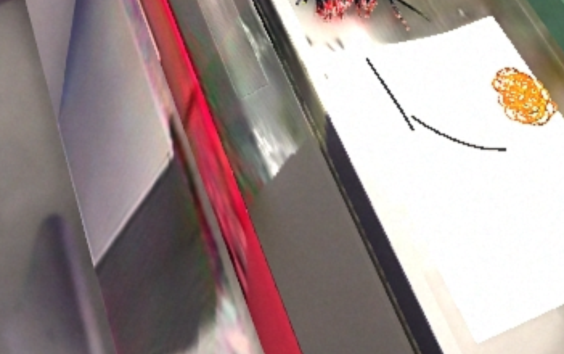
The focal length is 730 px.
The estimated depth of the white paper sheet located at column 519, row 205 from the camera is 652 millimeters.
A straight line from the white paper sheet located at column 519, row 205 to the industrial machine located at column 182, row 321 would be 374 millimeters long.
From the camera's viewpoint, the closer of the surface at column 245, row 172 and the surface at column 526, row 82 is the surface at column 245, row 172.
Along the camera's viewing axis, the industrial machine located at column 182, row 321 is 796 millimeters out.
The depth of the surface at column 82, row 86 is 1048 millimeters.
